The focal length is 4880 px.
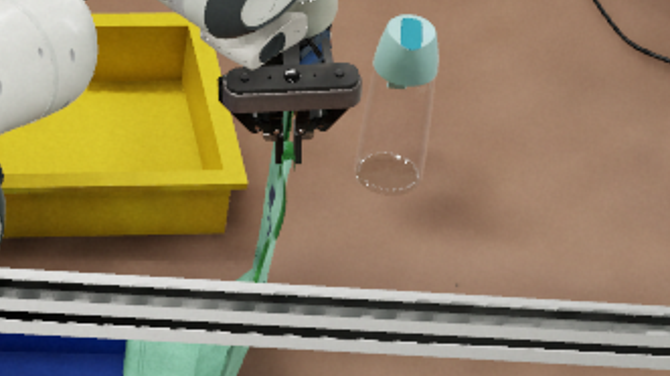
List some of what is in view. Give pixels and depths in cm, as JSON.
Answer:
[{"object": "clear container", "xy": [389, 132], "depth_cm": 509.5}]

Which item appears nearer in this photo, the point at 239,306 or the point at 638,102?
the point at 239,306

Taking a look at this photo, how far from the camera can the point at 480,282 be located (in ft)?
16.609

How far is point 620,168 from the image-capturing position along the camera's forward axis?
523.7 centimetres

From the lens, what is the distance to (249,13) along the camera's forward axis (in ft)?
13.844

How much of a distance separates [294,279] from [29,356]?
312 mm

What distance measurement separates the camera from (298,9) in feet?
14.129

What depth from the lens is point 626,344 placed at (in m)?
3.155

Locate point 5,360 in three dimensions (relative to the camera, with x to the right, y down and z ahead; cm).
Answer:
(-32.9, 17.3, 487.1)

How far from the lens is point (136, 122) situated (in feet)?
17.031

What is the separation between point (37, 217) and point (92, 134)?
0.596 feet

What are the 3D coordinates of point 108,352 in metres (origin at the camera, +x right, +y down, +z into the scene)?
(-0.228, 0.166, 4.897)

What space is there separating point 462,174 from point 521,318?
2051 mm

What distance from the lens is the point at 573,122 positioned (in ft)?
17.355

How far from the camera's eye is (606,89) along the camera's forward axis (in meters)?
5.341

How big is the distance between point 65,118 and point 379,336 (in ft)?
6.775

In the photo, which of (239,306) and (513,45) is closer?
(239,306)
